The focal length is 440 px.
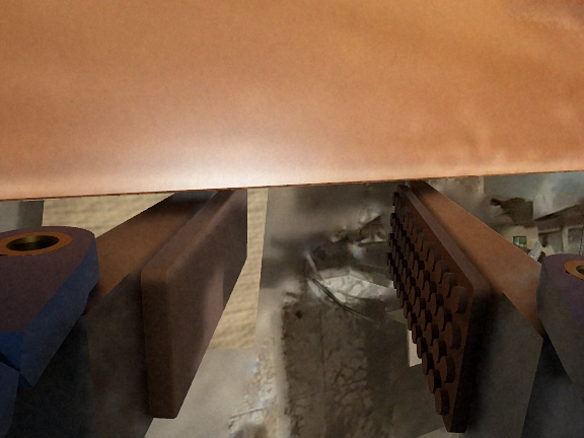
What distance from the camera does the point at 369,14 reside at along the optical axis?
0.267 feet

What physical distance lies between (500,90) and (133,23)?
76 mm

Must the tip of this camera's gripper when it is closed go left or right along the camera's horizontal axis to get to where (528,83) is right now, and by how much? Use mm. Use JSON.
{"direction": "right", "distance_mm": 49}

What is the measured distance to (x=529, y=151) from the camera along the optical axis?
10.0 centimetres

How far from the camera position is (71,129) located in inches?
2.47

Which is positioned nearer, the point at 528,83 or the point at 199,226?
the point at 199,226

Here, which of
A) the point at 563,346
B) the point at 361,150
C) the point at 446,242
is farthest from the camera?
the point at 361,150

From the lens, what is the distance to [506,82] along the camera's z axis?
9.6 cm

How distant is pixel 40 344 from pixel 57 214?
694 millimetres

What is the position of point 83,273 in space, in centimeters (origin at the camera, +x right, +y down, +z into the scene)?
(-1.7, 0.4, 3.8)

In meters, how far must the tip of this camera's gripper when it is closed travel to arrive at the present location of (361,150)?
0.025

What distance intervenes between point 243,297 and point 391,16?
708 mm

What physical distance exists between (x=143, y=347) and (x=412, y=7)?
0.077m

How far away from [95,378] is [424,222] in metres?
0.052

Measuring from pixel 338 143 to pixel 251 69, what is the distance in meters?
0.020

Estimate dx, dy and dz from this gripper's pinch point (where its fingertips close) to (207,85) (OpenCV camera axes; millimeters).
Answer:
(-19, -22, -31)

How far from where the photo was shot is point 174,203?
0.237 ft

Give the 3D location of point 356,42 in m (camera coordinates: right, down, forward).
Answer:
(0.012, -0.033, 0.080)

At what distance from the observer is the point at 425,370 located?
62mm

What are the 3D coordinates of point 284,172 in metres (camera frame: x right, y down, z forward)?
(-0.001, -0.008, 0.075)

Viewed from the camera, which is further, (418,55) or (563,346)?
(418,55)

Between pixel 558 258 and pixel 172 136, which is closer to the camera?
pixel 558 258

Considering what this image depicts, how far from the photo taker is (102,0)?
0.209ft

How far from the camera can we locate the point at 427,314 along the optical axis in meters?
0.064

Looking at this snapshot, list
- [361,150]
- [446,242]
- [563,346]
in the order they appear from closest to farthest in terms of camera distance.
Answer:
1. [563,346]
2. [446,242]
3. [361,150]

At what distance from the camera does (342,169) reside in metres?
0.080

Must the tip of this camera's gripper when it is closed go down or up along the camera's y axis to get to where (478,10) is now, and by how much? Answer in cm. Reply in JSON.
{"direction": "up", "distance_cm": 4.6}
